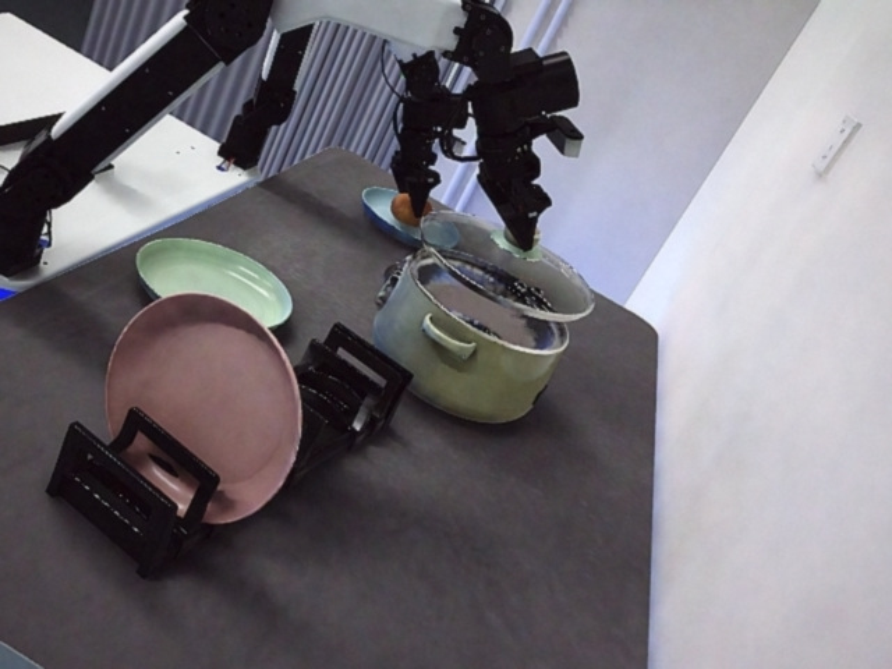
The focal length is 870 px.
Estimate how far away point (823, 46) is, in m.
1.80
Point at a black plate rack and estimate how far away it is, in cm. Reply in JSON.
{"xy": [141, 514], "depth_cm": 73.6}
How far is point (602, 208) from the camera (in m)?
2.45
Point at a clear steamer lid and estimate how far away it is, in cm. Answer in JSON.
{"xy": [558, 285], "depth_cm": 104.3}
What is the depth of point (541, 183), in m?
2.47
